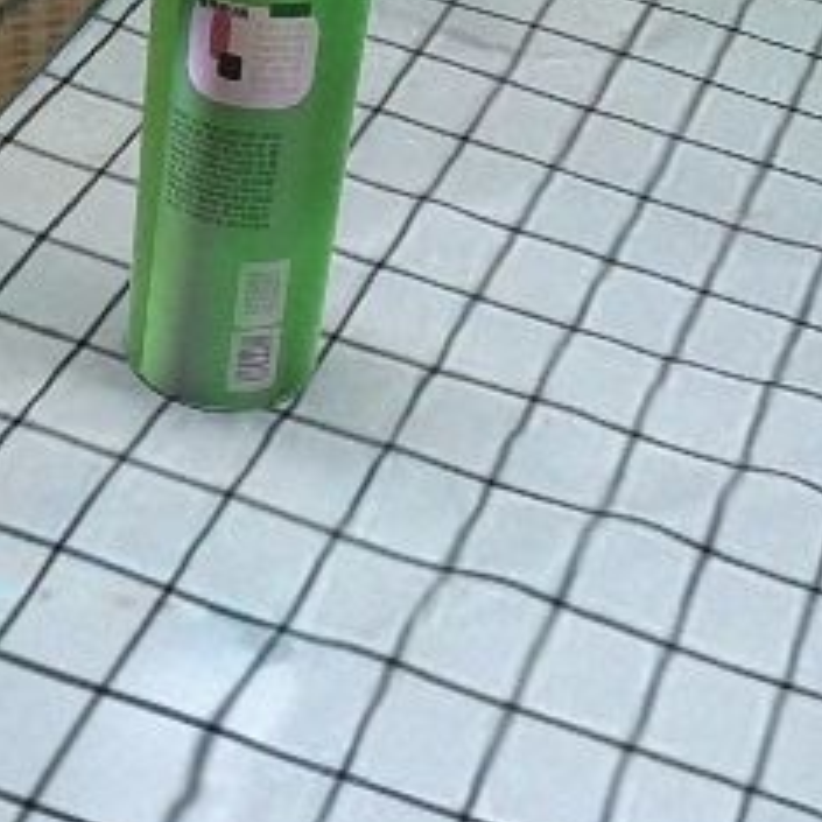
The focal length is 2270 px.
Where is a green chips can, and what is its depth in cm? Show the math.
Pixel: (211, 309)
Edge pixels: (140, 155), (346, 172)
Apparent size = sqrt((346 - 140)^2 + (172 - 155)^2) = 207 px
Actual size ≈ 6.6 cm
Depth = focal length * actual size / apparent size = 2270 * 6.6 / 207 = 72.4 cm
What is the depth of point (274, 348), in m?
0.77
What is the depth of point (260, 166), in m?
0.71
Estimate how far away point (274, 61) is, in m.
0.68
